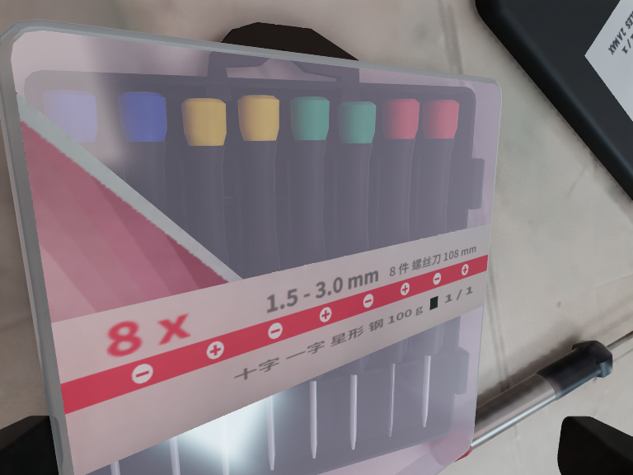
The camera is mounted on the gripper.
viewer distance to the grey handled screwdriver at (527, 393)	17.0 centimeters
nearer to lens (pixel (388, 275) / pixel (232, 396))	Pixel (232, 396)
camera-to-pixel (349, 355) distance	10.7 centimeters
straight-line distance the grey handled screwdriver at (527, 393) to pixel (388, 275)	10.1 centimeters
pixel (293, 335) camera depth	9.4 centimeters
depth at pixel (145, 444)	7.8 centimeters
